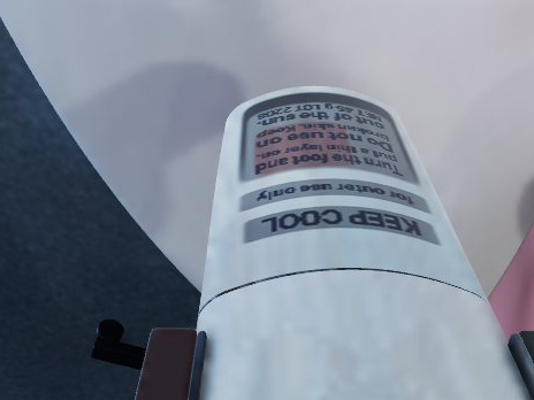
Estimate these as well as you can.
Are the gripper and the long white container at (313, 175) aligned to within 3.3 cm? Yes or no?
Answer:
yes
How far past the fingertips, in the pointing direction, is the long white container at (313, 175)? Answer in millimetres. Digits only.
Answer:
36
